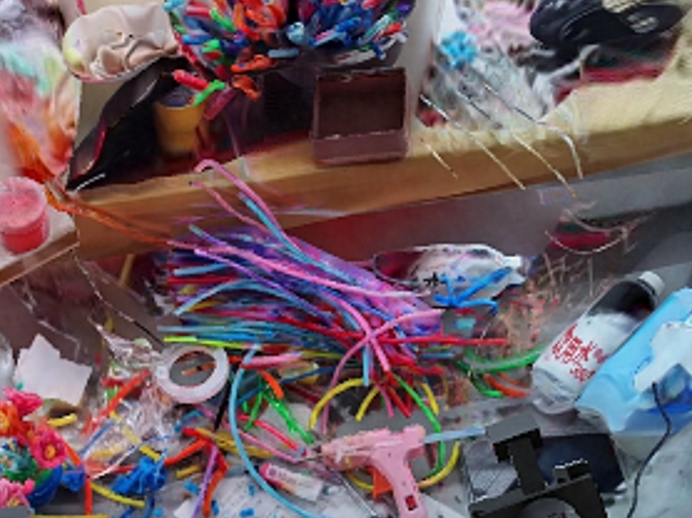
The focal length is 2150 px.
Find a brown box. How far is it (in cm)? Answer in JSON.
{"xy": [372, 98], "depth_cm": 231.0}
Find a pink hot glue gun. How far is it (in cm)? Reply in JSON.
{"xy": [349, 454], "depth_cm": 219.1}
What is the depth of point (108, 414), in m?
2.259
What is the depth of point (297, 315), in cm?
228.9
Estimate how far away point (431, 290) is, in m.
2.278
